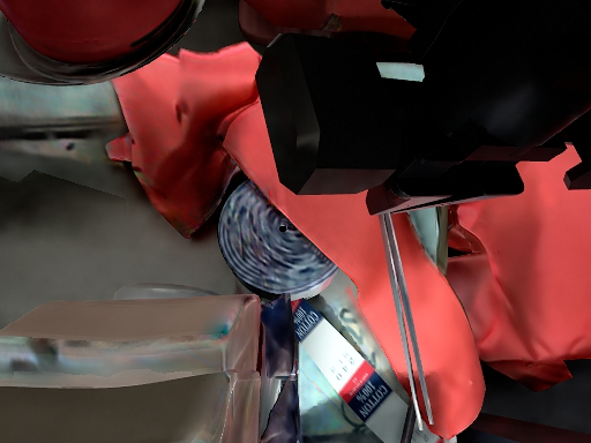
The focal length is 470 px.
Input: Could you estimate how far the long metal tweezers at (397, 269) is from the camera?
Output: 10.4 inches.
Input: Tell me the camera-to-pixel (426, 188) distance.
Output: 8.0 inches.
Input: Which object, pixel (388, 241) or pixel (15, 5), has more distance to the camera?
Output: Pixel (388, 241).
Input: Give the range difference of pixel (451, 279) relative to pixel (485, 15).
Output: 24.0 inches.
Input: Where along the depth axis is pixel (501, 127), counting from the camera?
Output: 6.9 inches.
